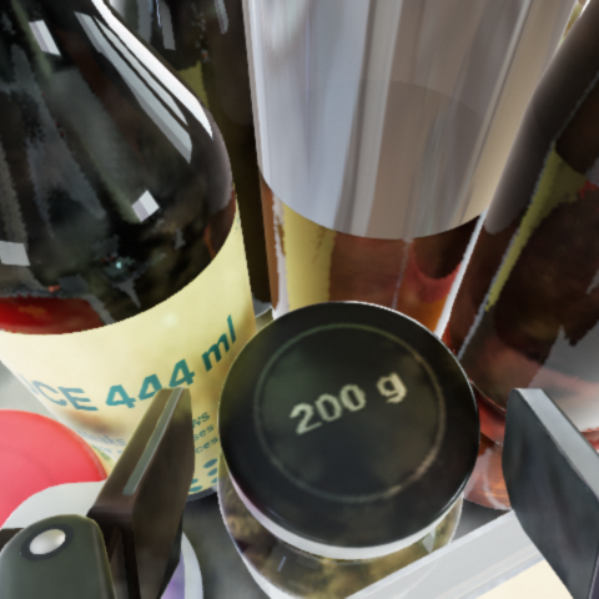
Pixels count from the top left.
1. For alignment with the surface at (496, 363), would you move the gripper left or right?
right
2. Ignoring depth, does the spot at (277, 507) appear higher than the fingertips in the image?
no
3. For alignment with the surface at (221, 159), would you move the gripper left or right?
left
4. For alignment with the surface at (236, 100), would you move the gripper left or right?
left
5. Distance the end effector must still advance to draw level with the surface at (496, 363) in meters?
roughly 0.013 meters
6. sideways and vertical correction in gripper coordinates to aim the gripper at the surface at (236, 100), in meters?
left by 0.031 meters; up by 0.065 meters
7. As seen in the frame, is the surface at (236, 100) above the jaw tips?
yes
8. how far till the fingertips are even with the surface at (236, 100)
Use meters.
roughly 0.058 meters
